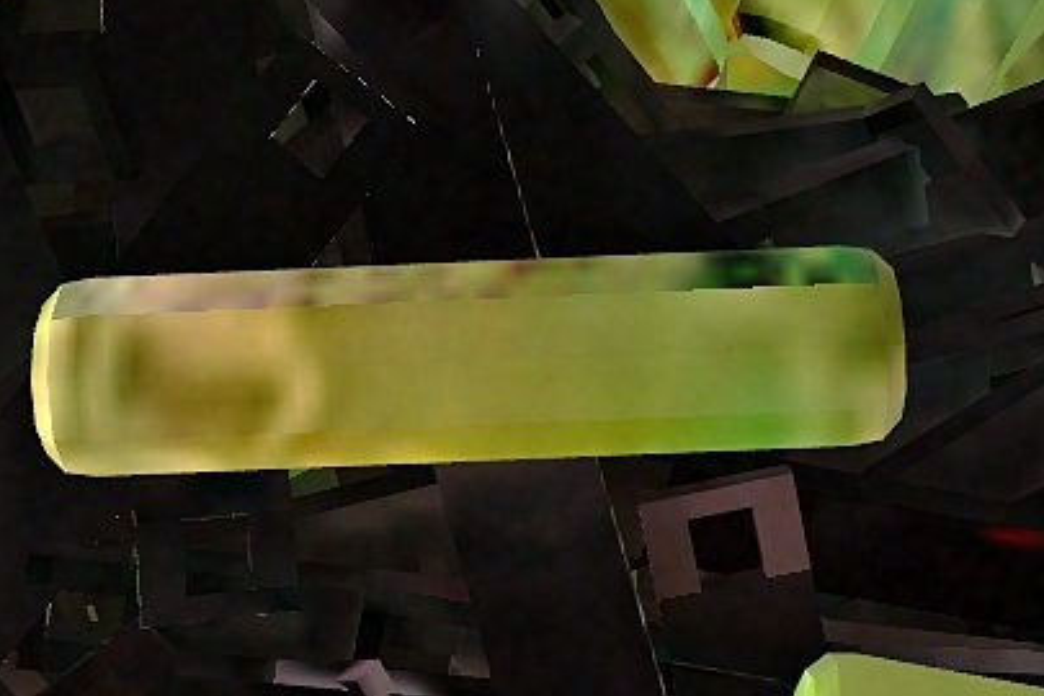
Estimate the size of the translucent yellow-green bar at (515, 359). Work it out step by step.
Physical span: about 3.8 cm
Endpoints: (31, 380), (904, 343)
Span in the image = sqrt((904 - 31)^2 + (380 - 343)^2) = 874 px
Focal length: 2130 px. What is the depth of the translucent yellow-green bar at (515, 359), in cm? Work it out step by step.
Distance from the camera = focal length * physical span / span in the image = 2130 * 3.8 / 874 = 9.3 cm
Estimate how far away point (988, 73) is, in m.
0.121
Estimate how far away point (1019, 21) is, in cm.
12.1
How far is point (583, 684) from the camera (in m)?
0.099
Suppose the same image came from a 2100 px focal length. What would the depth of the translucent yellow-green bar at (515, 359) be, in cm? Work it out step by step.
Distance from the camera = focal length * physical span / span in the image = 2100 * 3.8 / 874 = 9.1 cm
